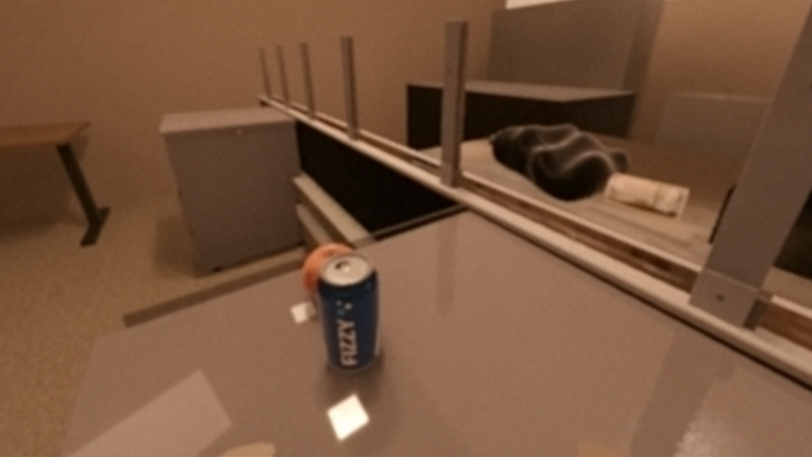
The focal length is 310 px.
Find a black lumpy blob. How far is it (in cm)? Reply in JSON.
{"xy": [541, 155], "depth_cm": 78.1}
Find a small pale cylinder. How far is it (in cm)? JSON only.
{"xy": [640, 199], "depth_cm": 65.3}
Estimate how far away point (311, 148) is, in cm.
176.5
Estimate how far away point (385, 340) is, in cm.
38.7
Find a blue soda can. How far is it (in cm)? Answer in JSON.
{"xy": [353, 338], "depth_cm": 32.0}
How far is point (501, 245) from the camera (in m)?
0.585
